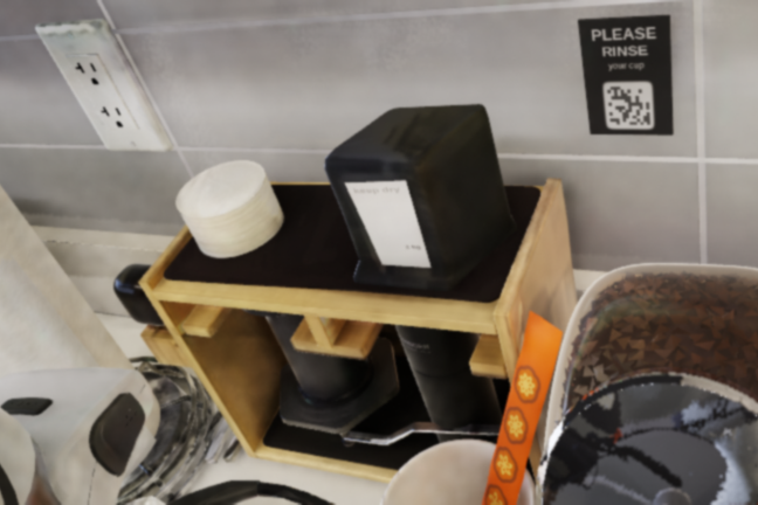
the black box width estimate:
9.1 centimetres
the black box camera depth:
42.0 centimetres
